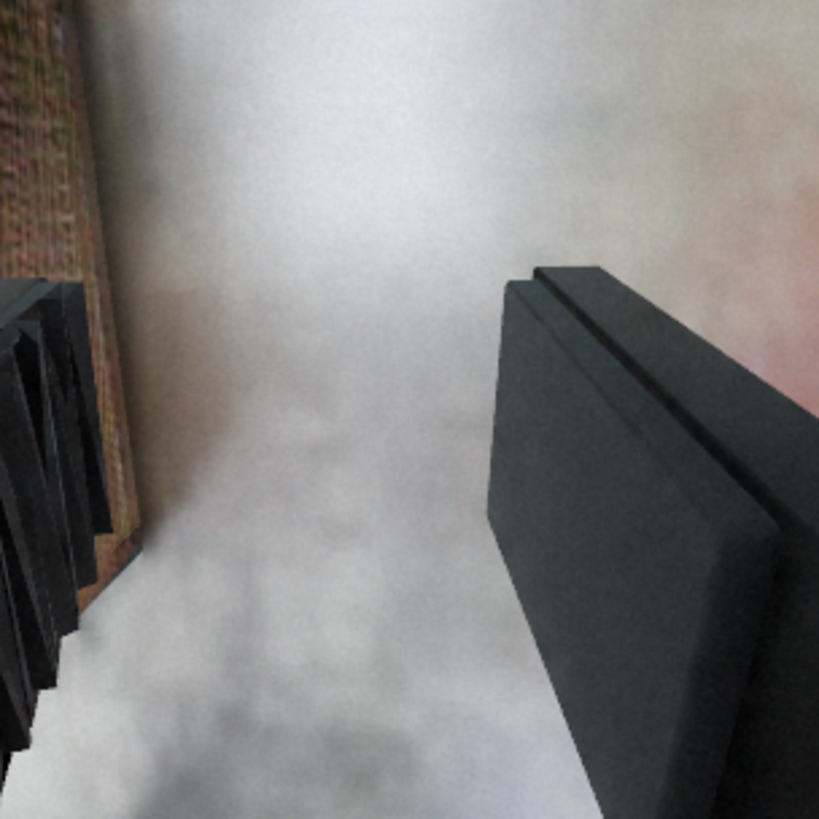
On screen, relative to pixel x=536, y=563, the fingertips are higher.
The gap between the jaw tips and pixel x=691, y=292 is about 7.2 inches.
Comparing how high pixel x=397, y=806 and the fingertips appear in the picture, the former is lower.
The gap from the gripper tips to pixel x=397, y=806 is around 10.3 inches.
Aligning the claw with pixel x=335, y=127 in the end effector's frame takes 0.4 inches to the right and 0.5 inches up.
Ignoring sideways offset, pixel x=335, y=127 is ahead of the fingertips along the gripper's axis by 6.8 inches.
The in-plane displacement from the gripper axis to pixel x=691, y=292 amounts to 4.3 inches to the right and 1.1 inches down.
